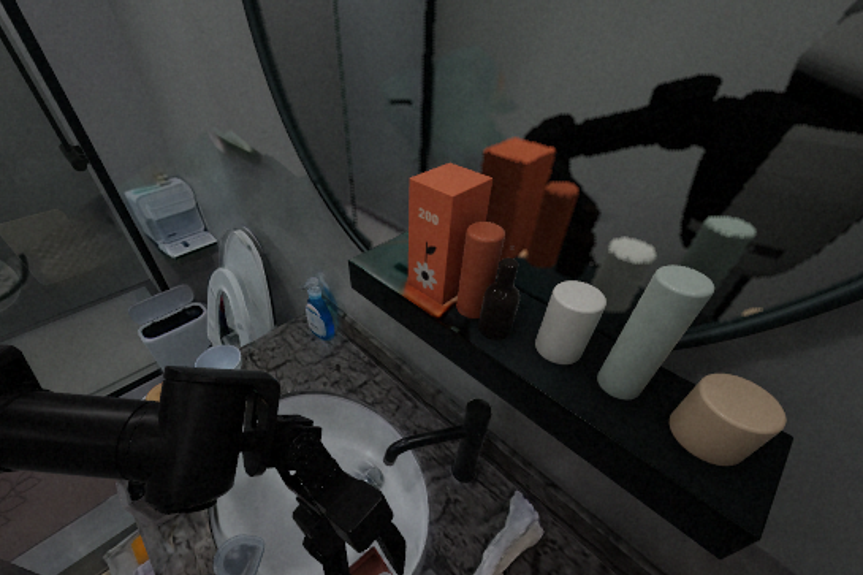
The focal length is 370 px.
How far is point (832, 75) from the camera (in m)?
0.206
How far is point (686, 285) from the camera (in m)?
0.251
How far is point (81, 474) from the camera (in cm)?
34.2
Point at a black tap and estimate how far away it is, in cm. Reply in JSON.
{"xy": [474, 436], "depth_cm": 57.8}
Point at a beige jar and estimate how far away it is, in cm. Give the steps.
Location: (721, 430)
Edge pixels: (691, 454), (760, 386)
Size in pixels = sqrt((760 - 691)^2 + (454 - 386)^2) = 97 px
True size ≈ 6.9 cm
Depth = focal length * true size / size in pixels = 370 * 6.9 / 97 = 26.3 cm
